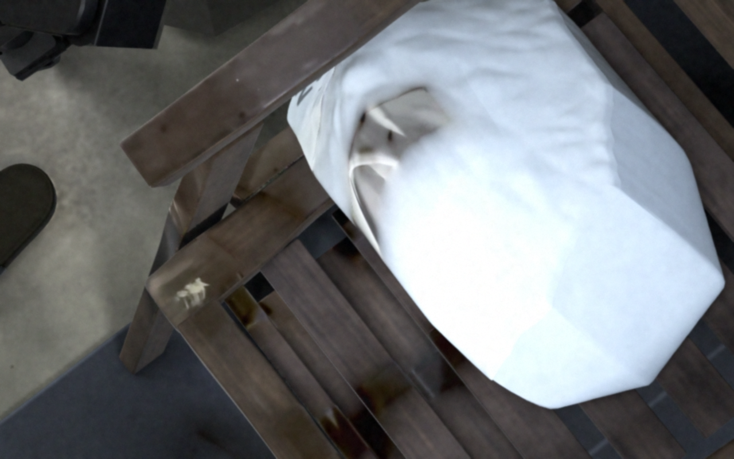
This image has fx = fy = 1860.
Measured in 3D, the distance from the white sack near (586, 198) to the spot at (442, 173) is 0.4 ft.
The segment joining the spot at (209, 302) and the spot at (320, 50) has a length of 0.9 ft.
Relative to the camera, the white sack near (586, 198) sits at a depth of 5.3 ft.
The camera sees the spot at (442, 173) at a depth of 5.3 ft.
